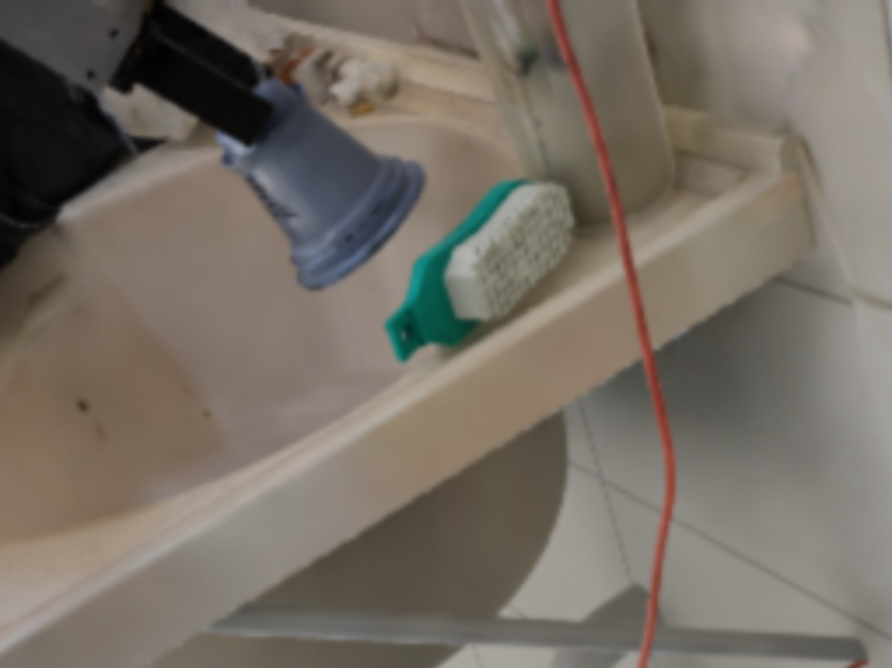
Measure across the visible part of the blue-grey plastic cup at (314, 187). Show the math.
Physical span ~ 9.8 cm
Edges: (255, 138), (384, 245)
Apparent span = sqrt((384 - 255)**2 + (245 - 138)**2) = 168 px
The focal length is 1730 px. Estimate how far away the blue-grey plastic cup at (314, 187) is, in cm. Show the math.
Distance = focal length * physical span / apparent span = 1730 * 9.8 / 168 = 100.9 cm
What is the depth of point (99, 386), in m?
1.280
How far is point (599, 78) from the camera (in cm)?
87.2
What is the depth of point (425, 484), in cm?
83.6
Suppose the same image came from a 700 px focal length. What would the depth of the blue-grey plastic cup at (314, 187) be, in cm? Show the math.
Distance = focal length * physical span / apparent span = 700 * 9.8 / 168 = 40.8 cm
